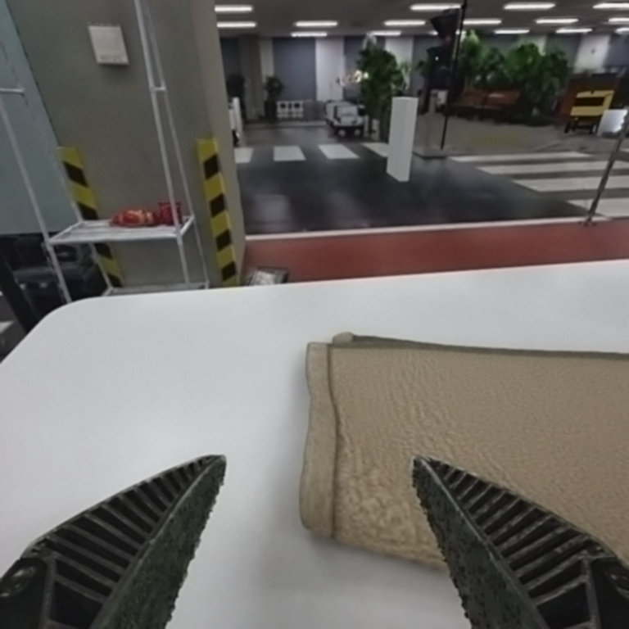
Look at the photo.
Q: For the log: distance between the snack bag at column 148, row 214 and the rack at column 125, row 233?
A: approximately 0.14 m
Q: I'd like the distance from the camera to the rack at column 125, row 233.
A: approximately 1.56 m
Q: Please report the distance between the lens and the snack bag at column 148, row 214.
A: approximately 1.62 m
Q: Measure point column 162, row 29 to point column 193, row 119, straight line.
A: approximately 0.32 m
